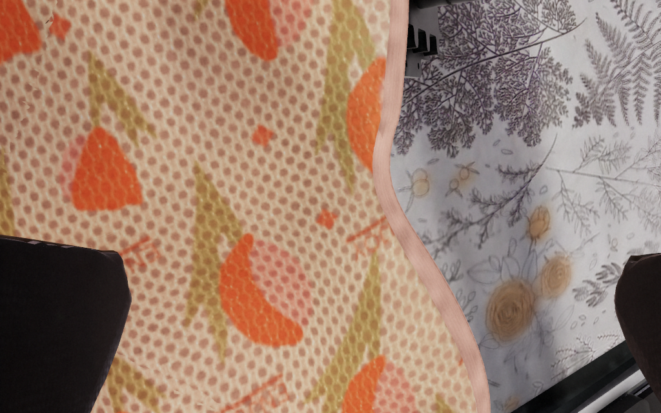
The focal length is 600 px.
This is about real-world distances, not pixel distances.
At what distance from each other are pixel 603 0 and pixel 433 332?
0.291 m

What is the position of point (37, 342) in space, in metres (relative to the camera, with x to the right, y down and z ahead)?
(-0.036, 0.017, 0.075)

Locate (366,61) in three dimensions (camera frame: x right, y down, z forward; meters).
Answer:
(0.010, -0.039, 0.162)

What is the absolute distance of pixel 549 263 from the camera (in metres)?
0.376

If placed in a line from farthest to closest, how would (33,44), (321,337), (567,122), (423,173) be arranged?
(567,122), (423,173), (321,337), (33,44)

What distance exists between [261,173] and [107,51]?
4.9 centimetres

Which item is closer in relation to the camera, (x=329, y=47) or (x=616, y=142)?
(x=329, y=47)

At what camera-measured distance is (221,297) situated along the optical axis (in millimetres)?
163

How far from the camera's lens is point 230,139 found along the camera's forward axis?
0.158m

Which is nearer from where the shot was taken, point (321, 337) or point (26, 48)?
point (26, 48)

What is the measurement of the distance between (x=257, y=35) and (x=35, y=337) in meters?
0.100

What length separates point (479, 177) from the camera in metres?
0.341

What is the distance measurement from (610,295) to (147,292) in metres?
0.346

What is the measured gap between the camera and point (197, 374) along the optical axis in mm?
164

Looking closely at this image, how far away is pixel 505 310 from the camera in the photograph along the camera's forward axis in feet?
1.190

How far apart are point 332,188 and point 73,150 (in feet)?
0.223

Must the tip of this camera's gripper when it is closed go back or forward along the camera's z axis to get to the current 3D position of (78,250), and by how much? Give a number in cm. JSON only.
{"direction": "back", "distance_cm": 1.8}

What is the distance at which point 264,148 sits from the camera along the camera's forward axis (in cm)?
16.1

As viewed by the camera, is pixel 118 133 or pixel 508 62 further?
pixel 508 62

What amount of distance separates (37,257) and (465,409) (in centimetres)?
13.9

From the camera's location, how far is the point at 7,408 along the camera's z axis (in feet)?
0.225

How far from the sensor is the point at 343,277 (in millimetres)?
169

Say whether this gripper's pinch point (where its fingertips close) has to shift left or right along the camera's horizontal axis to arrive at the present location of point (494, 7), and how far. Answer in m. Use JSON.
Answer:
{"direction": "right", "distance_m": 0.083}

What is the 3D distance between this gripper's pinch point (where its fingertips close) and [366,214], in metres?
0.065

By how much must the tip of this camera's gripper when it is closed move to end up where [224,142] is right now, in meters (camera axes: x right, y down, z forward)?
(-0.036, -0.023, 0.054)

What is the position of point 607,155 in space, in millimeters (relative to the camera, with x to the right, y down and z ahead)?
(179, -33, 389)

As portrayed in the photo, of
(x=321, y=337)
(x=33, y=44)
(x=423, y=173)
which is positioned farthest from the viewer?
(x=423, y=173)
